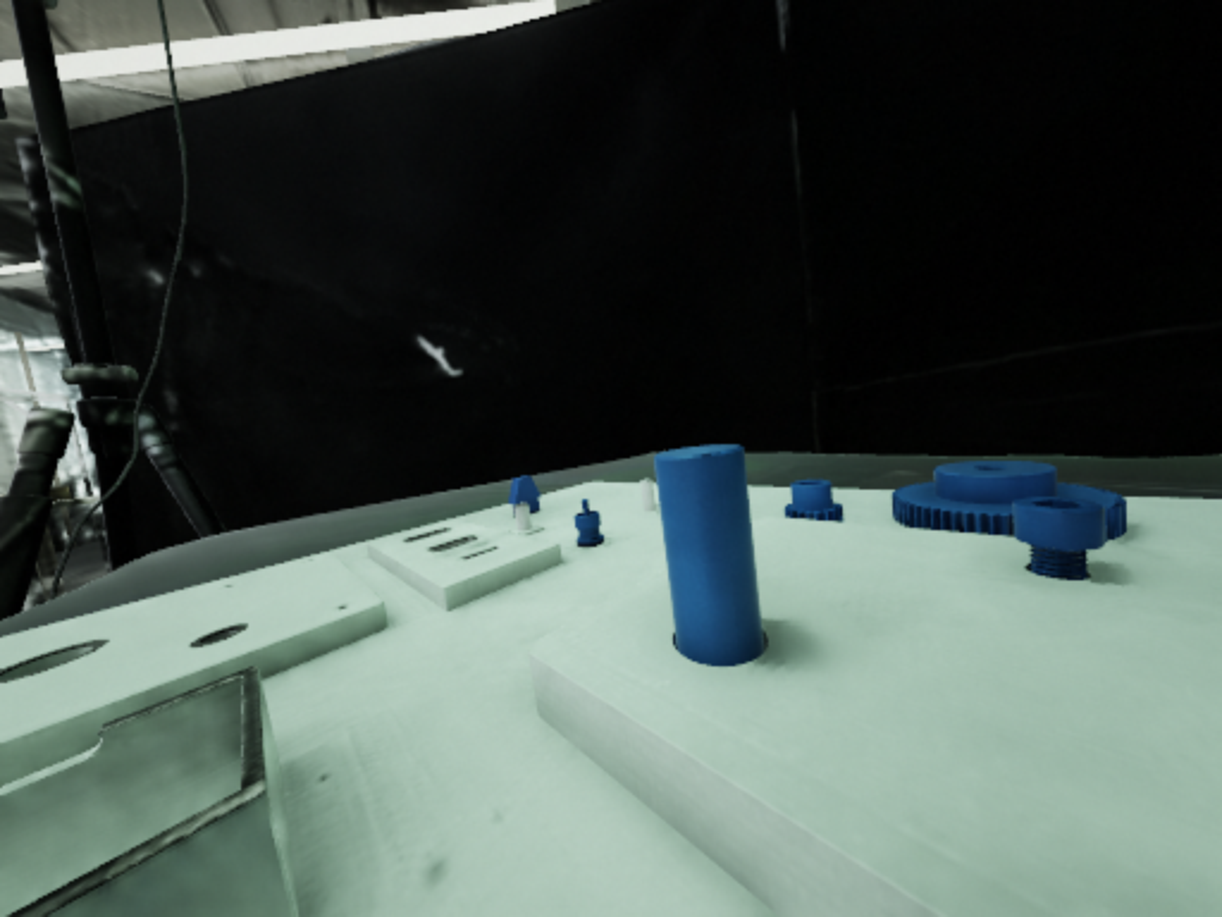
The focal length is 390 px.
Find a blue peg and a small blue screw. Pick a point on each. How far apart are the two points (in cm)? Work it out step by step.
Blue peg: at (712, 488), depth: about 6.3 cm
Small blue screw: at (1041, 524), depth: about 7.8 cm
Offset across the image: about 7.0 cm
Depth offset = 7.8 - 6.3 = 1.5 cm
Distance = sqrt(offset across the image^2 + depth offset^2) = sqrt(7.0^2 + 1.5^2) = 7.2 cm
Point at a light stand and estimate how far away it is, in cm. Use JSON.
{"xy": [110, 404], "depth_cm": 39.9}
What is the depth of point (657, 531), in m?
0.194
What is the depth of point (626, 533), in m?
0.197
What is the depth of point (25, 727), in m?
0.083
